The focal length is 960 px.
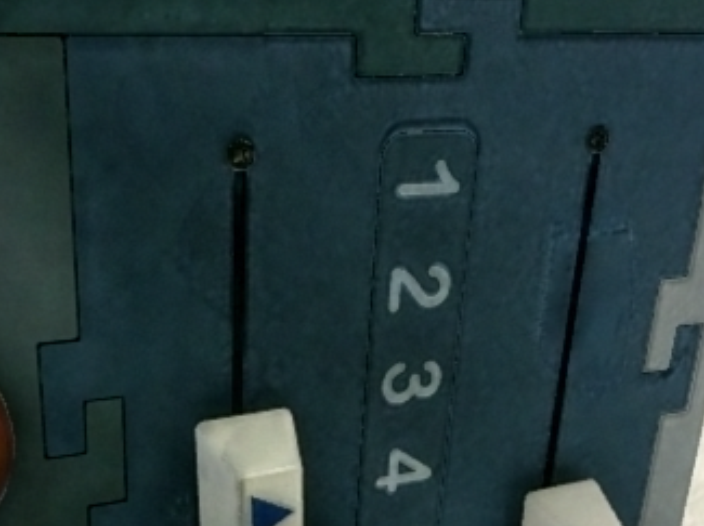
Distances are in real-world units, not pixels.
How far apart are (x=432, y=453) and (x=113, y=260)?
0.062m

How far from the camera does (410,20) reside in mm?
131

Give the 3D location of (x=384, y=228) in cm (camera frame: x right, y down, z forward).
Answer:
(0.4, -0.5, 13.8)

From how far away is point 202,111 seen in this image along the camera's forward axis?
4.80 inches

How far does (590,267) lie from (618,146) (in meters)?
0.019

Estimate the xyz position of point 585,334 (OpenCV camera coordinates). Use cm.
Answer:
(3.7, 1.2, 16.0)

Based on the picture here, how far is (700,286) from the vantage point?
6.60 inches

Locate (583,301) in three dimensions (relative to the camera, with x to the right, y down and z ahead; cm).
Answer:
(3.6, 0.7, 15.8)

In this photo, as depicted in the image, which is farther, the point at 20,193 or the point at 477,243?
the point at 477,243

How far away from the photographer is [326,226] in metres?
0.134

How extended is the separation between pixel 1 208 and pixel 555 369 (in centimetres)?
9.1

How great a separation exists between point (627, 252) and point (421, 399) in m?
0.040

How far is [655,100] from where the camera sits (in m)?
0.153

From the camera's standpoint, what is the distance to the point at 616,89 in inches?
5.87

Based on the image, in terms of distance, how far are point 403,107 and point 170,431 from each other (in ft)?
0.180

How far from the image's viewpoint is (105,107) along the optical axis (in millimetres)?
116

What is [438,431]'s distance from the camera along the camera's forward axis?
15.3 centimetres

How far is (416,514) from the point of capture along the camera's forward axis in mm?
155

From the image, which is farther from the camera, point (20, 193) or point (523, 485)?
point (523, 485)
